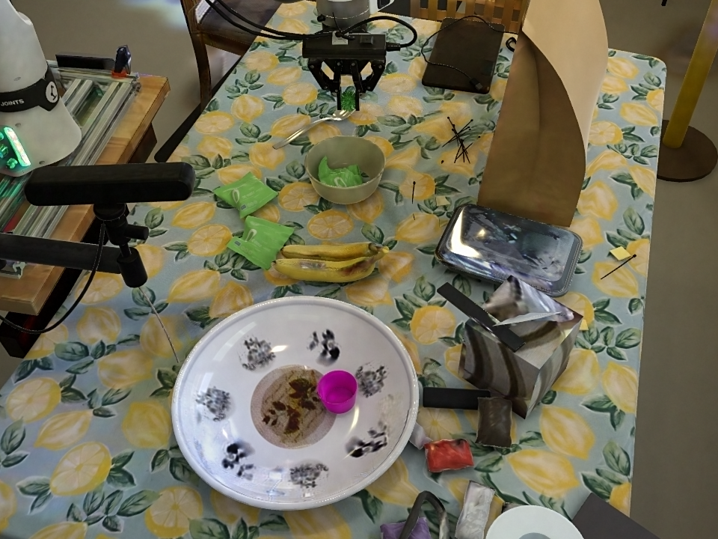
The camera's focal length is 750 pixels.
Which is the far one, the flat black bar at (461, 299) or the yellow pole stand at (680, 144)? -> the yellow pole stand
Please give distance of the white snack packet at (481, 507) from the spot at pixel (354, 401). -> 22.7 cm
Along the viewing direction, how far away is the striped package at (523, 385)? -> 102.2 cm
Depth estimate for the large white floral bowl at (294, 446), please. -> 103.5 cm
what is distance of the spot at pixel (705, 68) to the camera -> 233.4 cm
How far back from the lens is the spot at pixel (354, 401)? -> 106.5 cm
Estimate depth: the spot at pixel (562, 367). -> 109.2 cm
